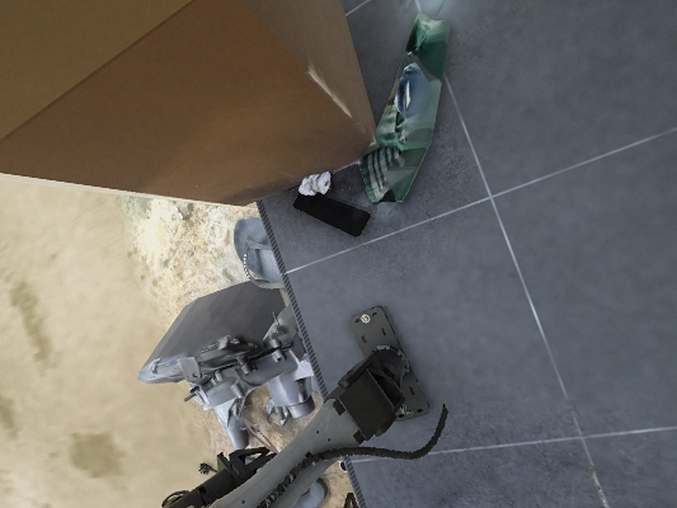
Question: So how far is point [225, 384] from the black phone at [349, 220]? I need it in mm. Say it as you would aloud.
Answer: four hundred twelve millimetres

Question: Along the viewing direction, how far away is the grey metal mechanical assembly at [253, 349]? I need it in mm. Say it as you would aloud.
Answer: six hundred twenty-four millimetres

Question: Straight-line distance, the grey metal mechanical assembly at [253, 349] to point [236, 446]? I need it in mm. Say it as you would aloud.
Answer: three hundred ninety-nine millimetres

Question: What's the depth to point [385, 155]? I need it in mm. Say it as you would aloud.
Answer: five hundred five millimetres

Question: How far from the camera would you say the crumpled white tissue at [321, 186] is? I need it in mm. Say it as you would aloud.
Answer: five hundred forty-five millimetres

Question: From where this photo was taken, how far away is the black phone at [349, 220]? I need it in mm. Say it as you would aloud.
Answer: five hundred forty-nine millimetres

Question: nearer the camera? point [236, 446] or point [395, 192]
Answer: point [395, 192]

